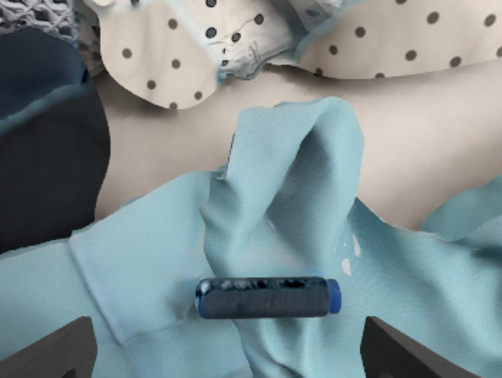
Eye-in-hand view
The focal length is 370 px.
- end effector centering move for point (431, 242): Right 84 millimetres, up 4 millimetres
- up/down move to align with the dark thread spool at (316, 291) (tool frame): Down 13 millimetres
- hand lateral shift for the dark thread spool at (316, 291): Right 35 millimetres
